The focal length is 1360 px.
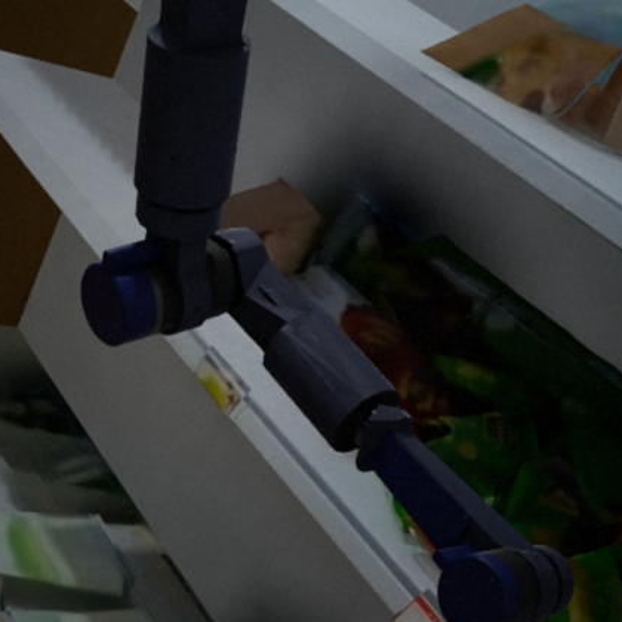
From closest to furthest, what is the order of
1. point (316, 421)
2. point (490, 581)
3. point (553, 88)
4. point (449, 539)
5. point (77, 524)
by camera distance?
point (490, 581) → point (449, 539) → point (316, 421) → point (553, 88) → point (77, 524)

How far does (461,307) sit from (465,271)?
6.2 centimetres

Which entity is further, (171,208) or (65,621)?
(65,621)

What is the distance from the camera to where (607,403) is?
58.15 inches

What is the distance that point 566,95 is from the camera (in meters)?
1.373

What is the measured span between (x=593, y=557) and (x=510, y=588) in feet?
1.383

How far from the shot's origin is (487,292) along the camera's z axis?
1.674 meters

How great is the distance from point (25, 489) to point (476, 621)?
1.357 meters

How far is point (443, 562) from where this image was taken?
0.904m

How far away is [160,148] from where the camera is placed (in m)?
0.965

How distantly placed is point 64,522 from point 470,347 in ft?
2.460

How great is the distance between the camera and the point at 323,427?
100.2 cm

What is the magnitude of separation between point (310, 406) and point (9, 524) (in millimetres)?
1071

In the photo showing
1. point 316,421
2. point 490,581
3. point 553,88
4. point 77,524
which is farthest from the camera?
point 77,524

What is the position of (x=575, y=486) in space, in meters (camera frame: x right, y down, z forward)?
(0.269, 0.179, 1.383)

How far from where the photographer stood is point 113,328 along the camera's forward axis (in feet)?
3.349

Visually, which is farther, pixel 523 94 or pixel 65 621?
pixel 65 621

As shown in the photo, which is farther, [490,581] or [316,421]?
[316,421]

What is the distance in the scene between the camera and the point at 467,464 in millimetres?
1420

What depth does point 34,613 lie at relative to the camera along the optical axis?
1.853 meters

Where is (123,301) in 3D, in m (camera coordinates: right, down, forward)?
(-0.139, -0.007, 1.002)

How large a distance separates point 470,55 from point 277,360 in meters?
0.549

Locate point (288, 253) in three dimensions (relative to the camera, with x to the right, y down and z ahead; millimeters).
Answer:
(-31, -76, 1806)
